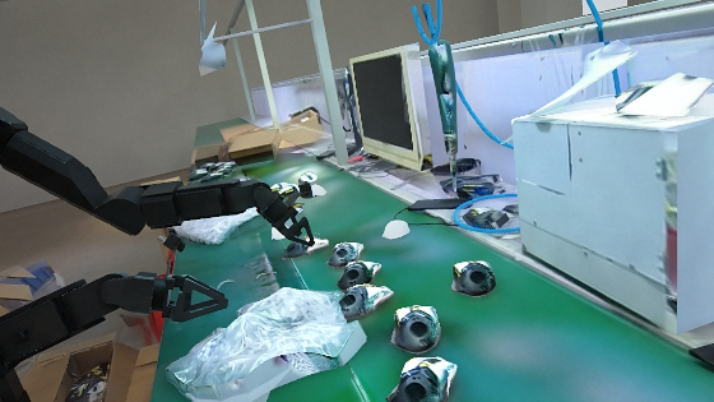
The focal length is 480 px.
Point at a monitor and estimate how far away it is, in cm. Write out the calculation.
Position in the image: (378, 111)
Edges: (383, 51), (404, 179)
Apparent size = √((404 − 383)² + (179 − 51)²) = 130 px
Physical size ≈ 43.8 cm
Distance = focal length × physical size / apparent size = 480 × 43.8 / 130 = 161.7 cm
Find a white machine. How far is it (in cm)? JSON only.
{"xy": [608, 217], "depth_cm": 67.9}
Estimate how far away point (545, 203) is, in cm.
82.4
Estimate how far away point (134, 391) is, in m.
1.670
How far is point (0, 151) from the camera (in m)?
1.059
